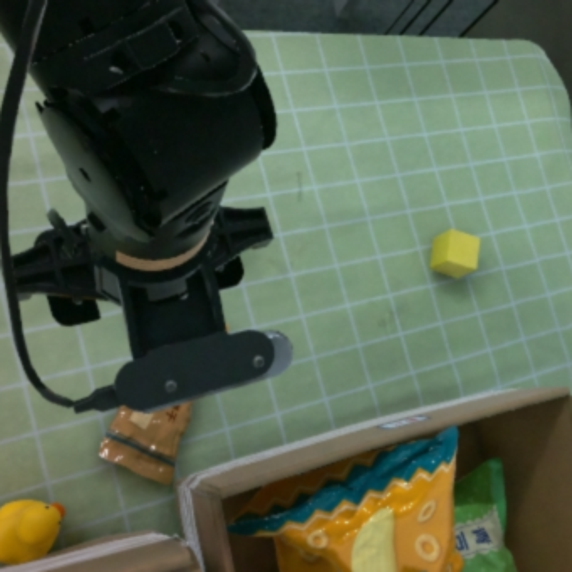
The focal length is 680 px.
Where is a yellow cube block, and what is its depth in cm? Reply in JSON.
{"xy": [448, 261], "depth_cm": 66.8}
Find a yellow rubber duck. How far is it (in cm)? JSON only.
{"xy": [31, 535], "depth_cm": 47.4}
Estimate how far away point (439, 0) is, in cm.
176.0
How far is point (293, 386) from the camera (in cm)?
61.5
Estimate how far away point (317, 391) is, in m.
0.624
